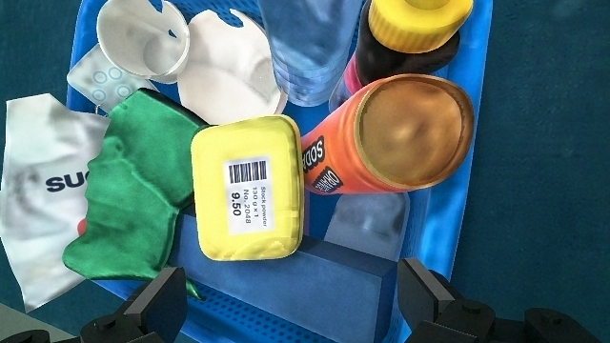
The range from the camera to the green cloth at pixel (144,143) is 0.321 m.
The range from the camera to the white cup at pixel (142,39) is 0.355 m.
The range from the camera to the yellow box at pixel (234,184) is 0.236 m.
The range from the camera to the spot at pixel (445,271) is 0.186 m.
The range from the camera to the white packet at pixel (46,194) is 0.307 m.
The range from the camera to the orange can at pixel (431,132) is 0.159 m.
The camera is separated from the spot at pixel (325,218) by 0.303 m.
